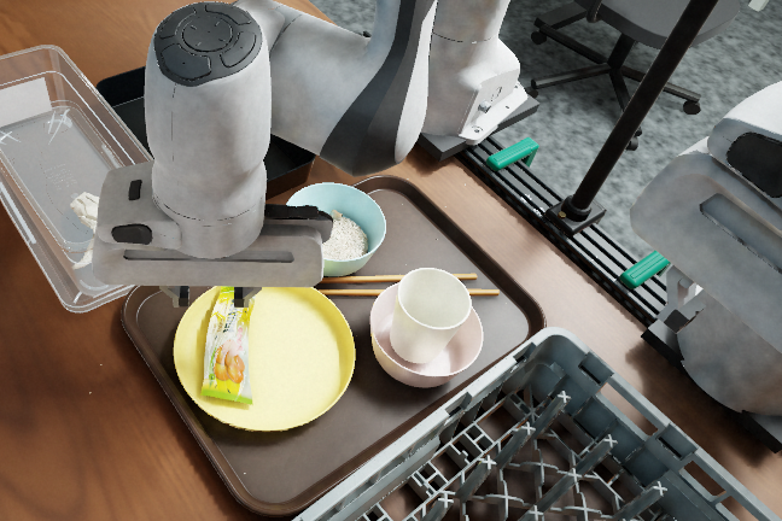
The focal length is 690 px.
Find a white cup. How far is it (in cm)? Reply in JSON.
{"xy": [421, 297], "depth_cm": 74.1}
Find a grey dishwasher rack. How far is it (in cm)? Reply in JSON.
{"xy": [549, 380], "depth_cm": 70.8}
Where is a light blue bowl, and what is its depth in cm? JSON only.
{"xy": [375, 229], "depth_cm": 81.9}
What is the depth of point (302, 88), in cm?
49.6
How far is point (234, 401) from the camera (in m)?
0.68
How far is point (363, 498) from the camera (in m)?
0.59
